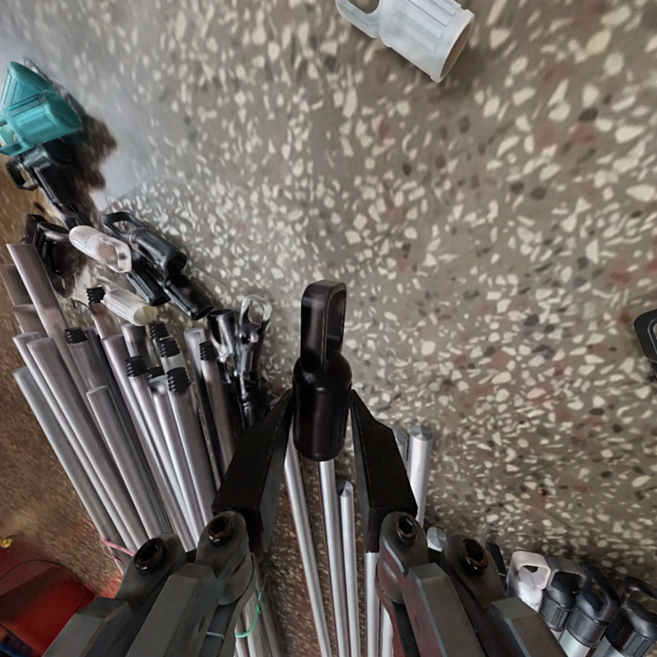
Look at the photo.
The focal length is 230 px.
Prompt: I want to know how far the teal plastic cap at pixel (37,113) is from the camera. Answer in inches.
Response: 8.2

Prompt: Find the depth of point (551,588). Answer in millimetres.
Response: 228

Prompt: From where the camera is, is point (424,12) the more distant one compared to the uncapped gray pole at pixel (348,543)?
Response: No.

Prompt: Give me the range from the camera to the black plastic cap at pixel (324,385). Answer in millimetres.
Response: 94

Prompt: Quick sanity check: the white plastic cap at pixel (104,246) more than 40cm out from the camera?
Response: No.

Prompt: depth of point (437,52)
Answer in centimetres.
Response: 13.0

